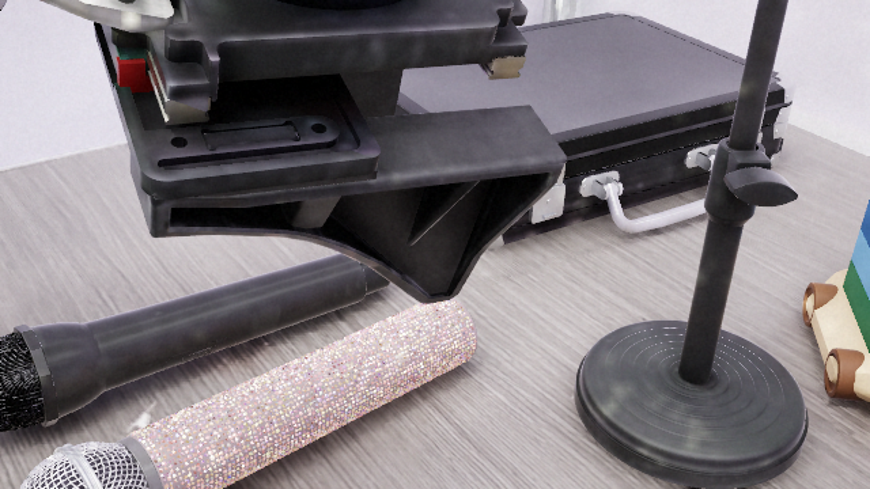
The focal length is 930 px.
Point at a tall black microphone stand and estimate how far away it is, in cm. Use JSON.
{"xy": [751, 410], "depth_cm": 44.9}
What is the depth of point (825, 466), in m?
0.448
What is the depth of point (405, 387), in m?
0.464
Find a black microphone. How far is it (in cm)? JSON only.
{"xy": [186, 330], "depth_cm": 47.4}
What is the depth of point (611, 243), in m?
0.622
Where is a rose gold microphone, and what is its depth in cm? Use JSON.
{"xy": [398, 341], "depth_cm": 46.0}
